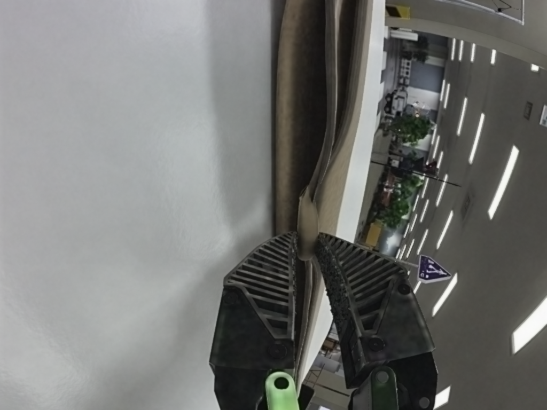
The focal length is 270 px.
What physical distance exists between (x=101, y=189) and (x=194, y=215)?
0.04 meters

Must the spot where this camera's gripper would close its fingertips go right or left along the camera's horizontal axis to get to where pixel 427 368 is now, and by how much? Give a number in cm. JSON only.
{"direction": "right", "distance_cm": 2.9}

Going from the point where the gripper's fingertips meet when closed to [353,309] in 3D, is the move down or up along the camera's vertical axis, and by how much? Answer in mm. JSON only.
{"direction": "down", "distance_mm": 20}

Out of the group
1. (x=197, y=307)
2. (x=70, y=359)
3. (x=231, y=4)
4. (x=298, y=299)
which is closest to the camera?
(x=70, y=359)

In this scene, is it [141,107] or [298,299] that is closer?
[141,107]

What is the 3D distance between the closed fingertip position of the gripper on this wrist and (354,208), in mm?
394

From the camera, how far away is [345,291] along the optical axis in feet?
0.28

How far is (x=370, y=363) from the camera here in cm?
6.4

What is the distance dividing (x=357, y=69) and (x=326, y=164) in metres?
0.05

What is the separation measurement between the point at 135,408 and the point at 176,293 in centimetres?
6.5

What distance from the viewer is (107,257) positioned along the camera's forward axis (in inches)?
2.63

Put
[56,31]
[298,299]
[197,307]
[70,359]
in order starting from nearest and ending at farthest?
[56,31] < [70,359] < [197,307] < [298,299]

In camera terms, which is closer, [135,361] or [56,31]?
[56,31]

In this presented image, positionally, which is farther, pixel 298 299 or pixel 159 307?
pixel 298 299

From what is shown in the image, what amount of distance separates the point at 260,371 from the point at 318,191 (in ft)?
0.32

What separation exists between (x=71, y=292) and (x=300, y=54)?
12.3cm

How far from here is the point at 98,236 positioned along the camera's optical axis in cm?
6.3

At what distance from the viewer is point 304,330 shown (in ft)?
0.66

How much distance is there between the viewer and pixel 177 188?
3.42 inches

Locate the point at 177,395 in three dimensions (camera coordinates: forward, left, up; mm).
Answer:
(116, 55, -108)

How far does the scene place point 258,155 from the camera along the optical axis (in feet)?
0.42

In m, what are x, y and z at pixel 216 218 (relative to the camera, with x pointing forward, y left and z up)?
(0.113, 0.025, -0.006)

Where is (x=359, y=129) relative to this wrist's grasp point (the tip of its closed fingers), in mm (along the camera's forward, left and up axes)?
(212, -104, 119)

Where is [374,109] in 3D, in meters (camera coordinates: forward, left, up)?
(0.434, -0.183, 0.172)

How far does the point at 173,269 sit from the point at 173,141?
49 mm

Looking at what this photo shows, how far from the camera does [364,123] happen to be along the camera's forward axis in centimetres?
36.5

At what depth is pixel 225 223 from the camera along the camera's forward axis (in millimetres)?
120
